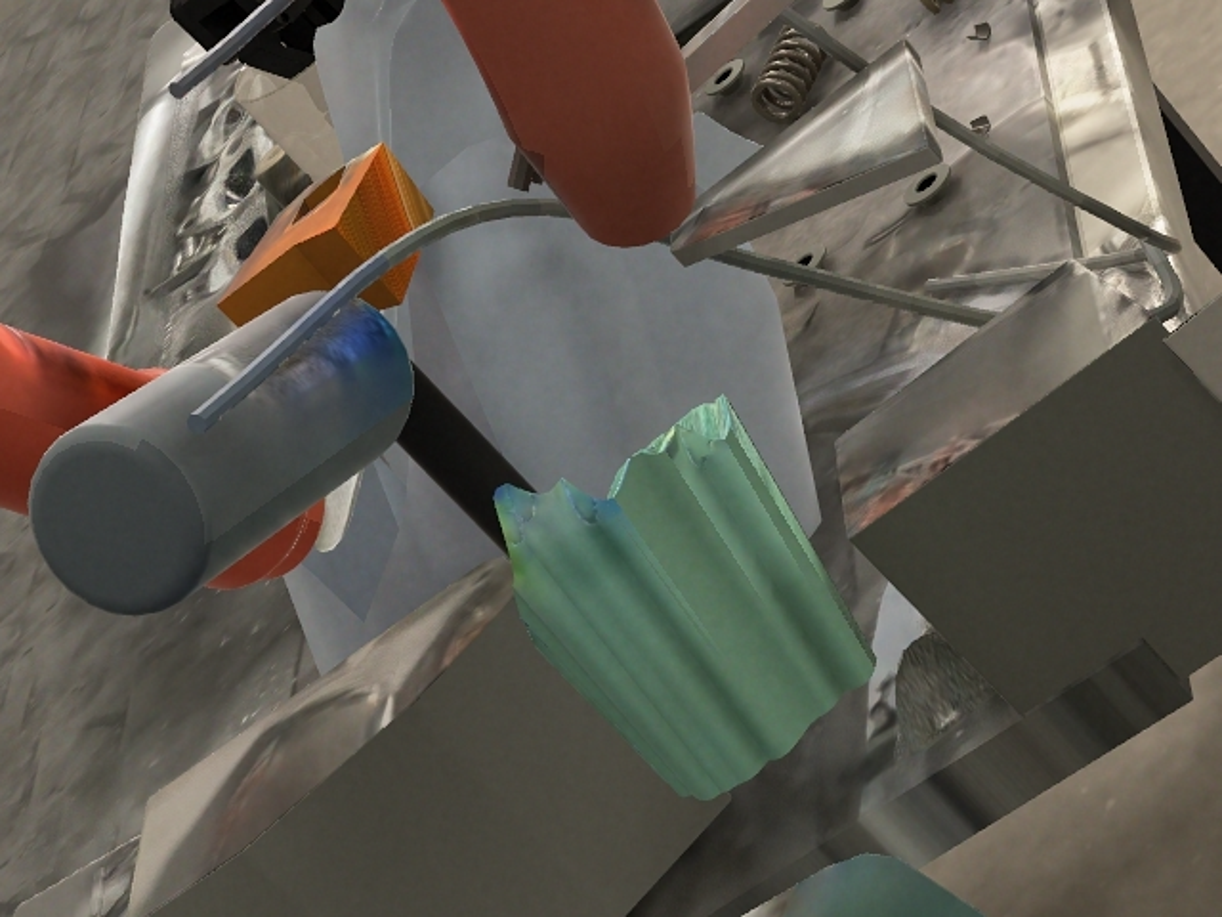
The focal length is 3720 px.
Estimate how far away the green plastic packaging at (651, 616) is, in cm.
117.8
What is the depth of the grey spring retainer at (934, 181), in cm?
163.2
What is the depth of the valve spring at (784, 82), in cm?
183.9
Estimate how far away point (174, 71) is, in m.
2.528
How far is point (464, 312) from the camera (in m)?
1.333
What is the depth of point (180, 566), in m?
1.116
